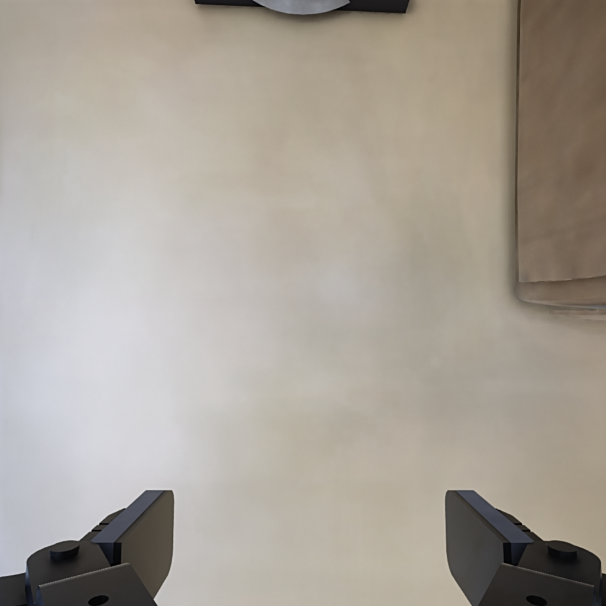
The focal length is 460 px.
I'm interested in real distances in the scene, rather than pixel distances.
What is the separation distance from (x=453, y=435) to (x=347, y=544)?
0.376ft

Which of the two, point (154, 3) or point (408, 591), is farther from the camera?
point (154, 3)

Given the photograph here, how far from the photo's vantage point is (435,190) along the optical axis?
362 mm

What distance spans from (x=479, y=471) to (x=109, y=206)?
35.3 cm

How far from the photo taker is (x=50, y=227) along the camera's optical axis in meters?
0.363

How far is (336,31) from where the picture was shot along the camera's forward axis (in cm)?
37.2

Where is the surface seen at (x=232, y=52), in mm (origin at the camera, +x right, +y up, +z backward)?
(-57, 203, -372)

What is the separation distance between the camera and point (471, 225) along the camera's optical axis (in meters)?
0.360

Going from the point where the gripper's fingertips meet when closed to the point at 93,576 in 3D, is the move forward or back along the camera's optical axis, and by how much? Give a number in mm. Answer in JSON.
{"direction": "back", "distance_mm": 64}

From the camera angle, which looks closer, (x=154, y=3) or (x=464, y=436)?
(x=464, y=436)

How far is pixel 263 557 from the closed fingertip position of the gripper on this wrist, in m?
0.252

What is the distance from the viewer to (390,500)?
34.6cm

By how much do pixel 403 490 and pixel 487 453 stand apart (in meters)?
0.069

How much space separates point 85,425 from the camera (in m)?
0.352

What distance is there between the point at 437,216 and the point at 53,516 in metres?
0.374

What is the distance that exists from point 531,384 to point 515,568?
318 millimetres

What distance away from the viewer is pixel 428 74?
0.369 meters

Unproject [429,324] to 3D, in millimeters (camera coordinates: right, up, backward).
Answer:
(98, -17, -355)

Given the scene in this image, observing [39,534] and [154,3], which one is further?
[154,3]

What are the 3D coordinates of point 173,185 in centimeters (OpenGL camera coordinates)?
(-10.3, 9.3, -36.4)

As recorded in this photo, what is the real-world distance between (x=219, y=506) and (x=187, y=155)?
273 mm

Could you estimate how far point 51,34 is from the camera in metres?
0.374

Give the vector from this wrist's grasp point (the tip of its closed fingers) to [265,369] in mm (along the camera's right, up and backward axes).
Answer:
(-31, 11, -224)

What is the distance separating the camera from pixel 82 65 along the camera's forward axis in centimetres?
37.2

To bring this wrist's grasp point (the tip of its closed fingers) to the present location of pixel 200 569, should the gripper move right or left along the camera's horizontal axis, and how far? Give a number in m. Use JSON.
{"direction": "left", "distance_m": 0.079}
